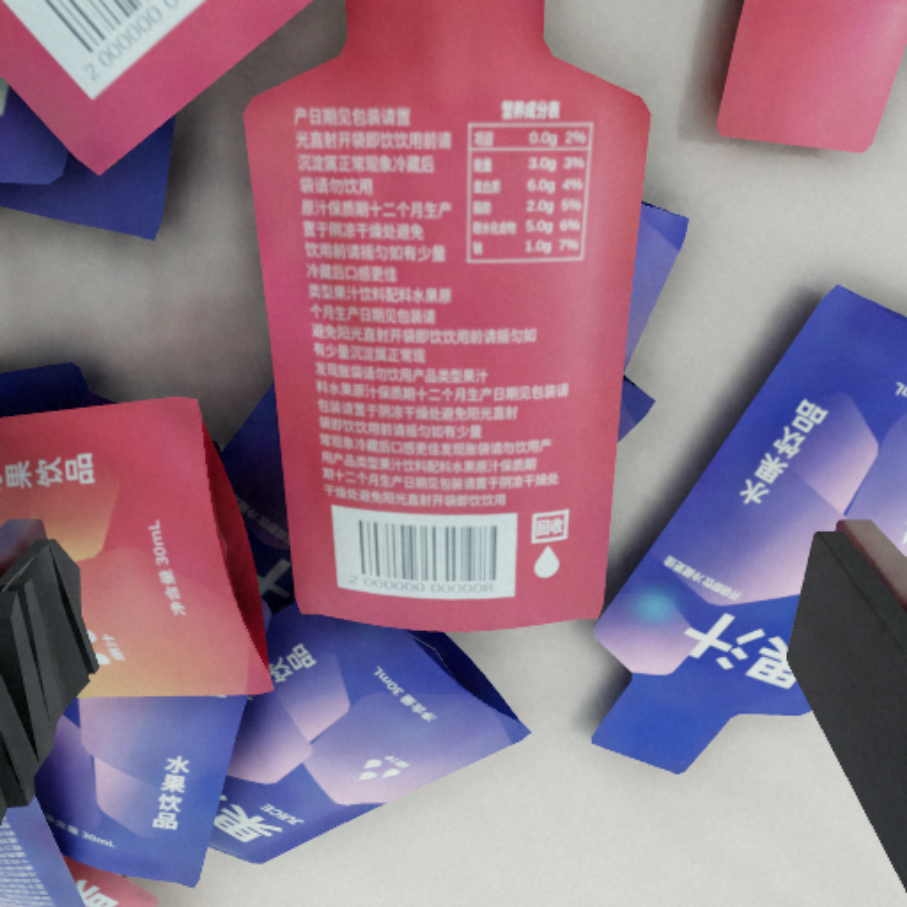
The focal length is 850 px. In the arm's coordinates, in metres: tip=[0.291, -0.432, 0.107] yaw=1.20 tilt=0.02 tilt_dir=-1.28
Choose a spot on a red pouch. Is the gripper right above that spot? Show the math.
Red pouch: pixel (502, 337)
Where the gripper would land: (449, 394)
Gap right in the picture ~ 0.010 m
Gap up in the picture ~ 0.011 m
Picture right, in the arm's axes = (cos(yaw), sin(yaw)) = (cos(1.20), sin(1.20)) = (0.362, 0.932)
Picture up, in the arm's axes = (-sin(yaw), cos(yaw)) = (-0.932, 0.362)
Move = gap right * picture right + gap up * picture up = 0.010 * (0.362, 0.932) + 0.011 * (-0.932, 0.362) = (-0.007, 0.013) m
New position = tip + move = (0.291, -0.432) + (-0.007, 0.013) = (0.284, -0.419) m
Distance to move = sqrt((-0.007)**2 + 0.013**2) = 0.015 m
Lined up (within 0.02 m)? 0.015 < 0.02, so yes
